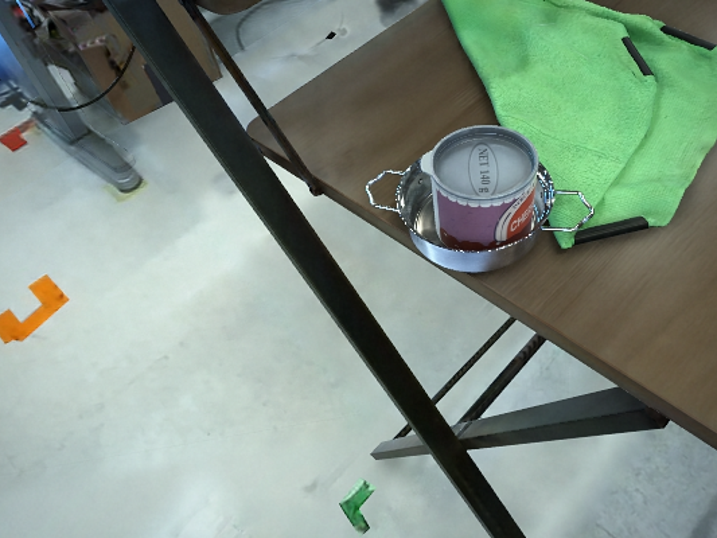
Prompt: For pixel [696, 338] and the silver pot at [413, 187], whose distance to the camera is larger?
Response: silver pot at [413, 187]

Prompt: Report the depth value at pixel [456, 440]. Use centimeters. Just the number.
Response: 60.7

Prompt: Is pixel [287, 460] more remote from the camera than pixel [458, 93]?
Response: Yes

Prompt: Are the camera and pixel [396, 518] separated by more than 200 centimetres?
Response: No

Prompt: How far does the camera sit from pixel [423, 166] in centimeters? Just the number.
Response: 35.6

